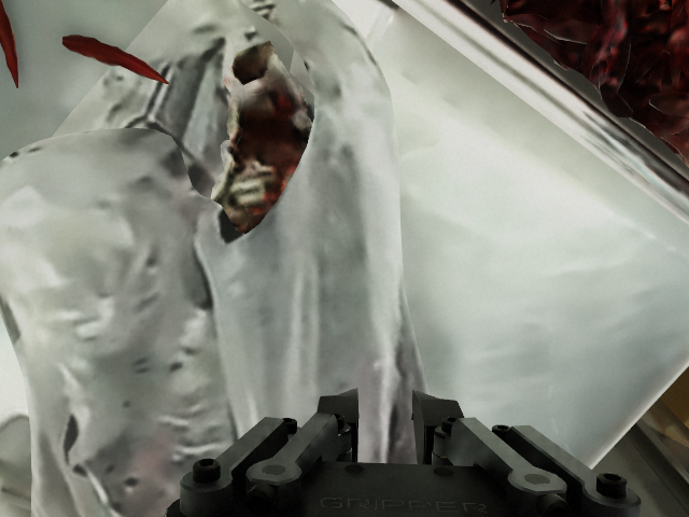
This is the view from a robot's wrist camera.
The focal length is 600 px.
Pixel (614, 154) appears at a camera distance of 30.2 centimeters.
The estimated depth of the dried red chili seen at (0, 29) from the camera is 33.5 centimeters.
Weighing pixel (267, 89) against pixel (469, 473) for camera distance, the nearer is pixel (469, 473).
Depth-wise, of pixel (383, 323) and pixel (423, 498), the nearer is pixel (423, 498).
